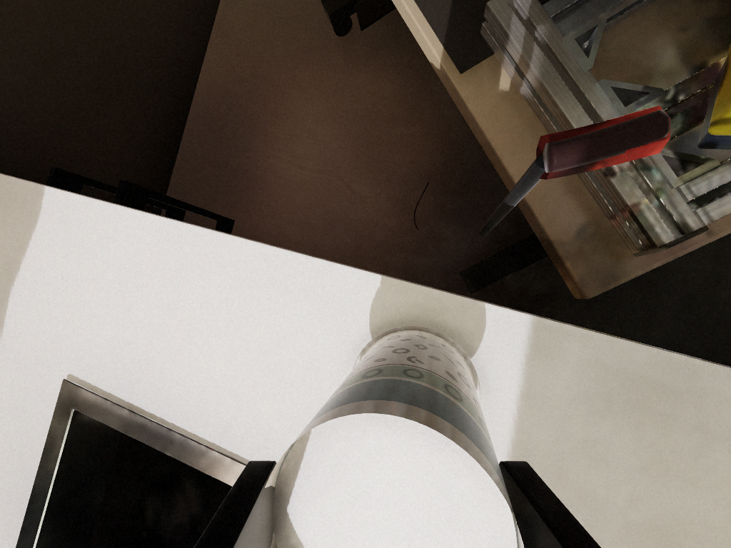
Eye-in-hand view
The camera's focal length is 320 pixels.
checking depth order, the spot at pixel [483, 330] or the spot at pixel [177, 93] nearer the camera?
the spot at pixel [483, 330]
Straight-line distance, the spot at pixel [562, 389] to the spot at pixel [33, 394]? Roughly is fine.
roughly 40 cm
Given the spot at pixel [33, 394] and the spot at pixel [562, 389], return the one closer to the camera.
the spot at pixel [562, 389]
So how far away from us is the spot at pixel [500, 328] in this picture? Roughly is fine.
roughly 19 cm
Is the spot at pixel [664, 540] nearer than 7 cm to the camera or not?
no
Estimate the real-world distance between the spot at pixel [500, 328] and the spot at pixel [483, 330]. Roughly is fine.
roughly 1 cm
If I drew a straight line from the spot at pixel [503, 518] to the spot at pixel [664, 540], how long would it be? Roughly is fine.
roughly 19 cm
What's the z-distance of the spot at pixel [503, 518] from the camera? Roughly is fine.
roughly 7 cm
